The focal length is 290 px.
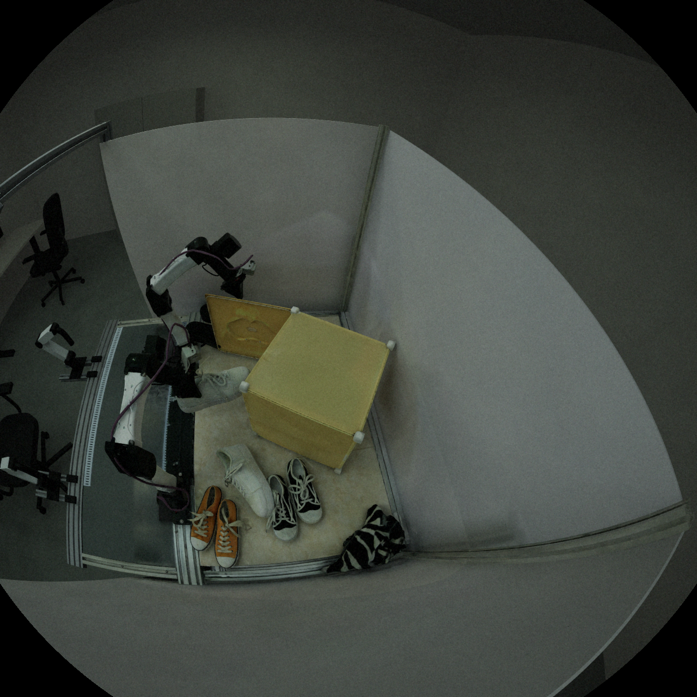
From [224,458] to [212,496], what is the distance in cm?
14.9

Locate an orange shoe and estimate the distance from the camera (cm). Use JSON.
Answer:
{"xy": [225, 558], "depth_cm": 70.1}

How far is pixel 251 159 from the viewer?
0.850 meters

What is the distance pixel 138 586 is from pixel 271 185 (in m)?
1.451

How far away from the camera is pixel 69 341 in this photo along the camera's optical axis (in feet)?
2.798

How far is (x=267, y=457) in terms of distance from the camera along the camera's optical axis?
998mm

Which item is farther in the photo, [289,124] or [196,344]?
[196,344]

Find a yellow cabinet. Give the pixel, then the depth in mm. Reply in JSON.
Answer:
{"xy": [336, 397], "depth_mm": 806}

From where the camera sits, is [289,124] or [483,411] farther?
[289,124]

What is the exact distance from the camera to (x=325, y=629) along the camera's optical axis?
0.959 feet

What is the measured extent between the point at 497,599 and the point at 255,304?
1.046 m

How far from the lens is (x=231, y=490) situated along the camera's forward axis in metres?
0.888

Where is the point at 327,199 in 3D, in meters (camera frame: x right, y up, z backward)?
(-0.085, 0.601, -1.062)

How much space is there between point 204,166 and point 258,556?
1376mm

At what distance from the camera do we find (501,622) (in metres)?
0.182

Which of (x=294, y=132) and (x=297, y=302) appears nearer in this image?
(x=294, y=132)

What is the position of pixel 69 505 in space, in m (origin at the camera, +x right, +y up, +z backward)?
(-1.103, -0.620, -0.640)

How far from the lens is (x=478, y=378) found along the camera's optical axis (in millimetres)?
556

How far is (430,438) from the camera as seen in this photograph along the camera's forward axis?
76.1 cm
